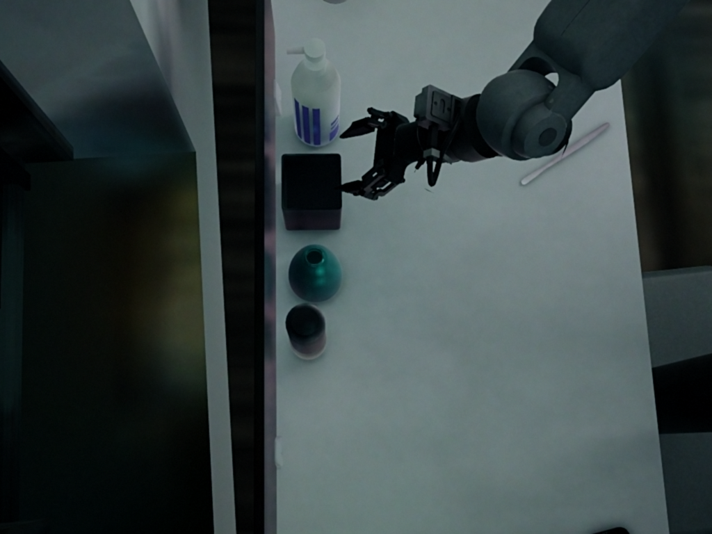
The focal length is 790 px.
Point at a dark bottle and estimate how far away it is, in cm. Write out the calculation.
Location: (303, 320)
Endpoints: (287, 333), (325, 329)
Apparent size = √((325 - 287)² + (333 - 329)²) = 38 px
Physical size ≈ 4.8 cm
Depth = focal length × physical size / apparent size = 790 × 4.8 / 38 = 99.8 cm
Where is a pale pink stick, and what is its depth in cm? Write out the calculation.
Location: (570, 150)
Endpoints: (520, 182), (609, 123)
Apparent size = √((609 - 520)² + (182 - 123)²) = 107 px
Physical size ≈ 18.2 cm
Depth = focal length × physical size / apparent size = 790 × 18.2 / 107 = 134.4 cm
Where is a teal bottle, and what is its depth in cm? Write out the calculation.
Location: (316, 277)
Endpoints: (288, 273), (341, 273)
Apparent size = 341 - 288 = 53 px
Physical size ≈ 7.9 cm
Depth = focal length × physical size / apparent size = 790 × 7.9 / 53 = 117.8 cm
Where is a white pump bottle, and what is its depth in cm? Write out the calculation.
Location: (314, 107)
Endpoints: (292, 95), (340, 89)
Apparent size = √((340 - 292)² + (95 - 89)²) = 48 px
Physical size ≈ 6.9 cm
Depth = focal length × physical size / apparent size = 790 × 6.9 / 48 = 113.6 cm
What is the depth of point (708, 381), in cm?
122.8
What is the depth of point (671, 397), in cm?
136.0
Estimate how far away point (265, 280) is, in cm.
98.2
